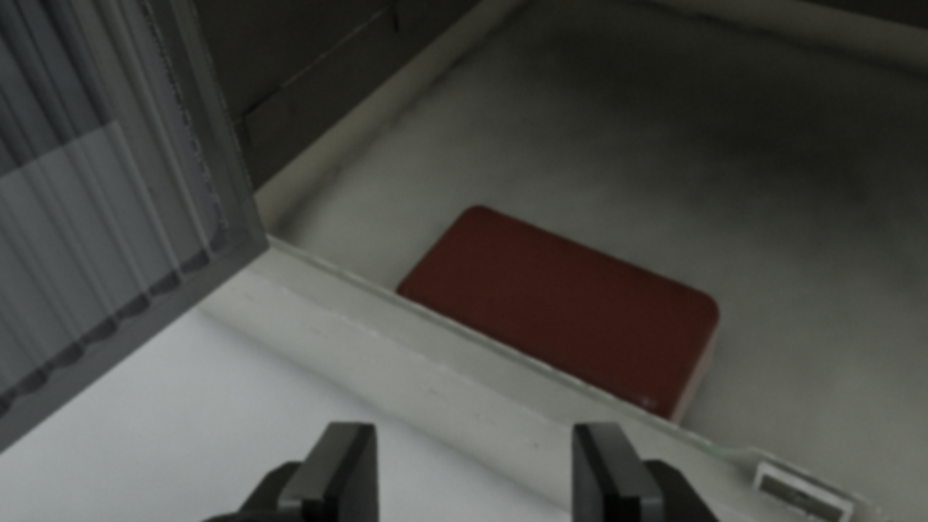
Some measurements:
Query: Give me the in-plane correction for aiming the gripper at point <270, 129>. [cm] Use signs: + is left and down.
Result: [8.6, -7.0]
Query: What's the move from fingertips to point <647, 97>, per gripper axis (cm)? Count left and down and forward as positive.
Result: [-7.7, -9.3, 28.7]
Query: Operator question: is point <363, 334> to the gripper's left in this view? True or false?
Result: True
Query: Report the distance point <363, 334> lies ahead of the fingertips along the gripper's heading. [cm]
Result: 14.5
